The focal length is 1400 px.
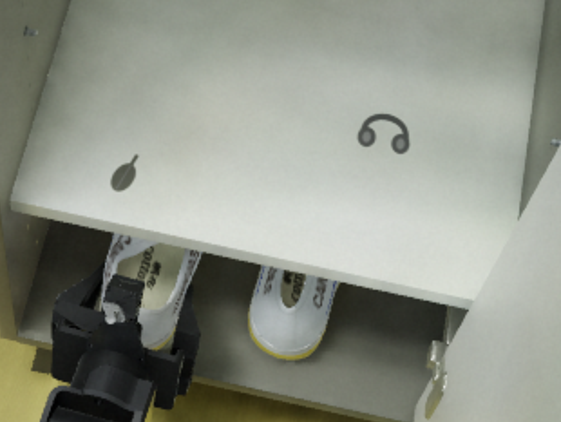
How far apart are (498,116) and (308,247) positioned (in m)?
0.190

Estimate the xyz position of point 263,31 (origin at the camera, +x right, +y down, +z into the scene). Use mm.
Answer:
(-14, -140, 1108)

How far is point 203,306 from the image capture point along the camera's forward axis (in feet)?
3.969

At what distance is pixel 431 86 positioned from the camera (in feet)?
3.612

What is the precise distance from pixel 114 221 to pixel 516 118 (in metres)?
0.321

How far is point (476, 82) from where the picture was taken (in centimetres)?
110.7

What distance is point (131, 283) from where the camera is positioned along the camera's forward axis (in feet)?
3.371

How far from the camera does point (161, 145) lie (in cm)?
104.9

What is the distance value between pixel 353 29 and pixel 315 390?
0.990 ft

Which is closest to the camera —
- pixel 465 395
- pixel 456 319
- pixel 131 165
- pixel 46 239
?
pixel 465 395

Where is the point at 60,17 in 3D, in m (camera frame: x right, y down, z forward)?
(-0.169, -0.149, 1.077)

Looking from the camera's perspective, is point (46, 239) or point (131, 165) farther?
point (46, 239)

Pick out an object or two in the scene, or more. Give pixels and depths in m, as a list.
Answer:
- cabinet shelf [418,120]: 1.084 m

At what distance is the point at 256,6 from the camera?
3.672ft

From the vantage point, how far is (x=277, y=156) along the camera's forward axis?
105.5 centimetres

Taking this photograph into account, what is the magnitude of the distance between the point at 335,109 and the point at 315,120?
0.061ft

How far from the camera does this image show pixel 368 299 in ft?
4.042
